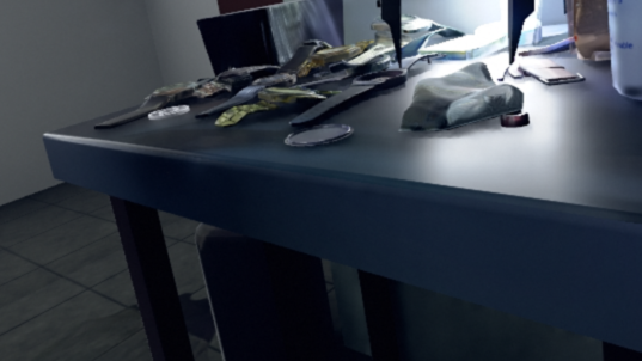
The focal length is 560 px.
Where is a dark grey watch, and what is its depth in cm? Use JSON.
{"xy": [398, 79], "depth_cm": 47.1}
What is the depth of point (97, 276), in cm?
162.5
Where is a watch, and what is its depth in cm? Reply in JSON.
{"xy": [341, 54], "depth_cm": 59.9}
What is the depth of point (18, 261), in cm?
186.0
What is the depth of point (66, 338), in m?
1.320
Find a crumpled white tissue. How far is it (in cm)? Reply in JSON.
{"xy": [439, 108], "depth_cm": 32.6}
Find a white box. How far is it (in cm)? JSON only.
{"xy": [481, 46], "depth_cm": 54.7}
